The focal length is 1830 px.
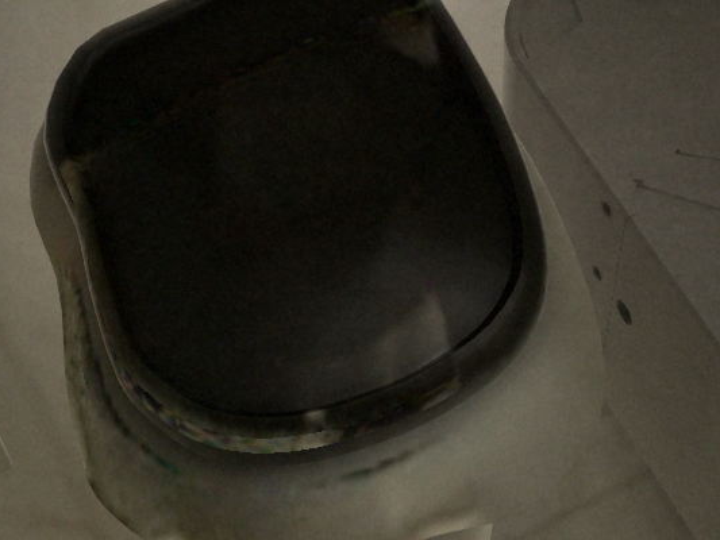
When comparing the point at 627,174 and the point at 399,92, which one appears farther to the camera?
the point at 627,174

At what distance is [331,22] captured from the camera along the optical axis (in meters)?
0.727

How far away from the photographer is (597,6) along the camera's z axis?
0.928 metres

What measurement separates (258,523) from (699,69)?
1.202 ft

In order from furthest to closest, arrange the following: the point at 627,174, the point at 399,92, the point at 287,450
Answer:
the point at 627,174
the point at 399,92
the point at 287,450

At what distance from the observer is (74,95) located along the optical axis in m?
0.720

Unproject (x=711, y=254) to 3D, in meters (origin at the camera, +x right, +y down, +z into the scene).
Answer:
(0.164, -0.007, 0.856)

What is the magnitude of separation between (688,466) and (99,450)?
0.366 m

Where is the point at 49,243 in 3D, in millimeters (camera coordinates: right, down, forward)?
(-126, -11, 743)

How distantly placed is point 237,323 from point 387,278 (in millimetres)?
57

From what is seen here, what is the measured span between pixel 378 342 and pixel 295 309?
0.032m

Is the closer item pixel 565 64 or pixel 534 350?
pixel 534 350

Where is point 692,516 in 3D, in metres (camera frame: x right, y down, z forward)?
(0.176, 0.130, 0.970)

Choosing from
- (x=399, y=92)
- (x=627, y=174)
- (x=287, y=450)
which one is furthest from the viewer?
(x=627, y=174)

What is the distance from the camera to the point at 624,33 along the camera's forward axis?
36.17 inches

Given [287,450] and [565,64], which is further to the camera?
[565,64]

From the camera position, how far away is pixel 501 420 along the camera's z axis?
0.681 meters

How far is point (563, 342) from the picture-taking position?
697 millimetres

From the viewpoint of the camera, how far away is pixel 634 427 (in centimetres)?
99.6

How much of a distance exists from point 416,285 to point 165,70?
0.140 m

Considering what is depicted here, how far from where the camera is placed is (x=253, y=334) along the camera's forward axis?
65.8cm

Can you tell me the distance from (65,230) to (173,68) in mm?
78

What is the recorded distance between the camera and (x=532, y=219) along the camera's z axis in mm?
685
